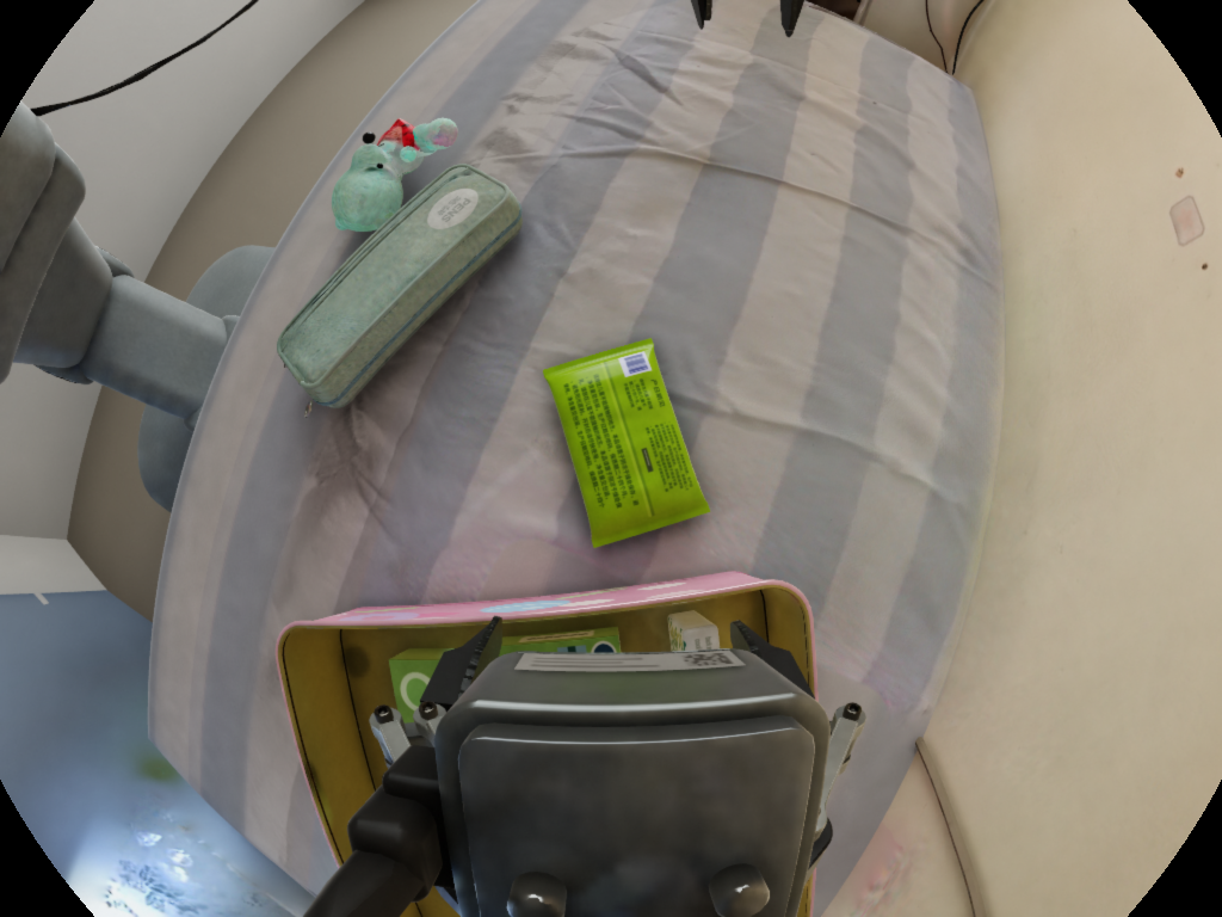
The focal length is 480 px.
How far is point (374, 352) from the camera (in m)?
0.268
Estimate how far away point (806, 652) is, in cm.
20.4
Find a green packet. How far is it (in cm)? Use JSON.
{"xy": [619, 429], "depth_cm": 26.4}
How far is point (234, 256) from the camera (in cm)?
69.4
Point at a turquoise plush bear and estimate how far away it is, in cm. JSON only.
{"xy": [382, 196], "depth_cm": 27.5}
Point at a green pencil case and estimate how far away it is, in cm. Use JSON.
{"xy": [430, 266], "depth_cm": 26.1}
